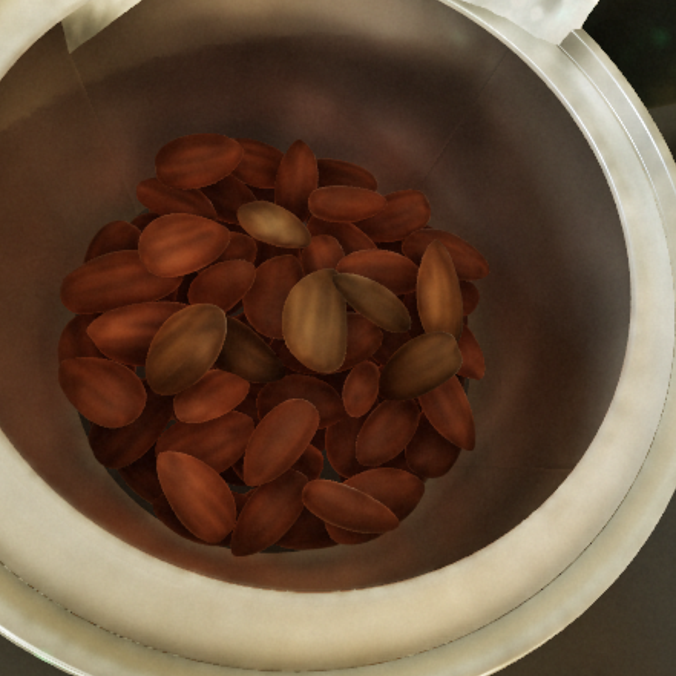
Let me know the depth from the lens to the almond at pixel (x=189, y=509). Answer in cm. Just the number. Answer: 7.6
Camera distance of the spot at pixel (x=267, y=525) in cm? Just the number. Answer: 8.0
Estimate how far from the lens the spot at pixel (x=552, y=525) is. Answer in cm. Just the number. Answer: 4.7
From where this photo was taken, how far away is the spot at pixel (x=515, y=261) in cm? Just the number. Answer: 9.1
